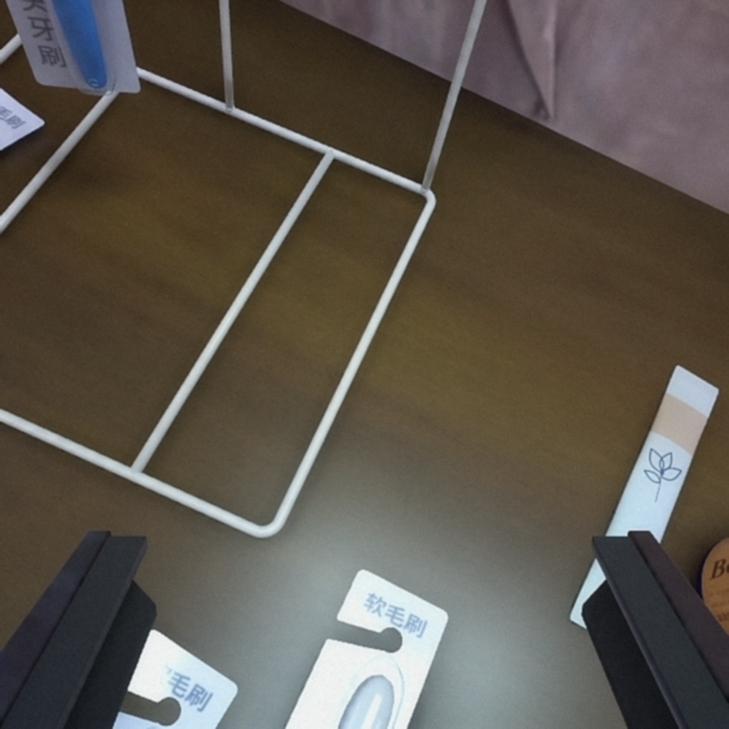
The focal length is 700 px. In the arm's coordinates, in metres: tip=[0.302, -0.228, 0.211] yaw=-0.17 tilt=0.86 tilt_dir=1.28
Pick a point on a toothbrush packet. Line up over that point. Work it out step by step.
Toothbrush packet: pixel (347, 689)
Spot straight below the gripper: (323, 608)
Gap right in the image ≈ 0.009 m
Gap up in the image ≈ -0.030 m
Image right, in the arm's axes = (cos(yaw), sin(yaw)) = (cos(-0.17), sin(-0.17)) = (0.986, -0.169)
Image up, in the arm's axes = (-sin(yaw), cos(yaw)) = (0.169, 0.986)
Move = gap right · image right + gap up · image up = 0.009 · (0.986, -0.169) + (-0.030) · (0.169, 0.986) = (0.004, -0.031) m
New position = tip + move = (0.302, -0.228) + (0.004, -0.031) = (0.306, -0.259) m
Distance to move = √(0.004² + (-0.031)²) = 0.031 m
Lined up already (within 0.02 m)? 0.031 ≥ 0.02, so no
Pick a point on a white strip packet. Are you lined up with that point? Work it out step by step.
White strip packet: pixel (645, 505)
Spot straight below the gripper: (323, 608)
Gap right in the image ≈ 0.142 m
Gap up in the image ≈ 0.046 m
Image right, in the arm's axes = (cos(yaw), sin(yaw)) = (cos(-0.17), sin(-0.17)) = (0.986, -0.169)
Image up, in the arm's axes = (-sin(yaw), cos(yaw)) = (0.169, 0.986)
Move = gap right · image right + gap up · image up = 0.142 · (0.986, -0.169) + 0.046 · (0.169, 0.986) = (0.148, 0.021) m
New position = tip + move = (0.302, -0.228) + (0.148, 0.021) = (0.450, -0.207) m
Distance to move = √(0.148² + 0.021²) = 0.149 m
Lined up (within 0.02 m)? 0.149 ≥ 0.02, so no
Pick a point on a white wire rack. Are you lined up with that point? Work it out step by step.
White wire rack: pixel (229, 319)
Spot straight below the gripper: (323, 608)
Gap right in the image ≈ -0.048 m
Gap up in the image ≈ 0.129 m
Image right, in the arm's axes = (cos(yaw), sin(yaw)) = (cos(-0.17), sin(-0.17)) = (0.986, -0.169)
Image up, in the arm's axes = (-sin(yaw), cos(yaw)) = (0.169, 0.986)
Move = gap right · image right + gap up · image up = -0.048 · (0.986, -0.169) + 0.129 · (0.169, 0.986) = (-0.026, 0.135) m
New position = tip + move = (0.302, -0.228) + (-0.026, 0.135) = (0.276, -0.093) m
Distance to move = √((-0.026)² + 0.135²) = 0.137 m
Lined up (within 0.02 m)? 0.137 ≥ 0.02, so no
